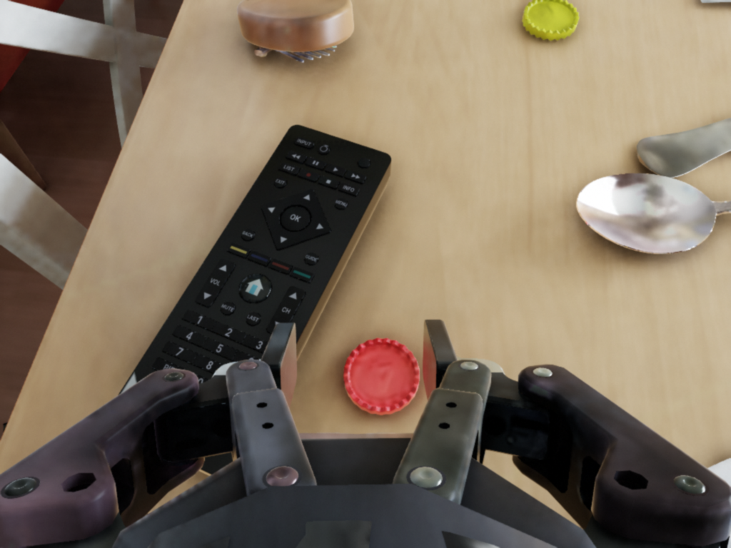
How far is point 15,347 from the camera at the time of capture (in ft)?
3.470

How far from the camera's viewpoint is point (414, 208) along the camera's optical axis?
0.942 ft

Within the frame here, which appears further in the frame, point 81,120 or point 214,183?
point 81,120

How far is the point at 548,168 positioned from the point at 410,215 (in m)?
0.078

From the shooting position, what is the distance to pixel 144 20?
57.77 inches

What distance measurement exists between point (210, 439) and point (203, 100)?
0.759ft

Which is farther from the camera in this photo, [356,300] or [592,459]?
[356,300]

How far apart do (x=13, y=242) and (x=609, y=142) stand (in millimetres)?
356

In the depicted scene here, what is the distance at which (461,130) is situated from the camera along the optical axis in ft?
1.017

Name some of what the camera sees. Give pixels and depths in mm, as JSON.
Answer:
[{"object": "brown wooden thumb piano", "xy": [327, 21], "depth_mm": 304}, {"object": "yellow disc", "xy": [540, 23], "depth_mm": 340}, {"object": "red disc", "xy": [379, 362], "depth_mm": 245}, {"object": "silver spoon", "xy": [639, 207], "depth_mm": 280}]

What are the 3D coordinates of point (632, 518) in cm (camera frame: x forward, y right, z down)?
(10.1, 4.7, 4.3)

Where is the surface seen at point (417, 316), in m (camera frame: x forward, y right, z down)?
(0.260, 0.023, 0.019)

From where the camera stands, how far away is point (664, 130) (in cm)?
30.6

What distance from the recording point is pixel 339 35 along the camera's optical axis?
314mm

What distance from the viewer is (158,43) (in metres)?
0.467

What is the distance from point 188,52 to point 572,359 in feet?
0.908

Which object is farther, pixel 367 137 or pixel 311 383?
pixel 367 137

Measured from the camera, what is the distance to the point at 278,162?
270mm
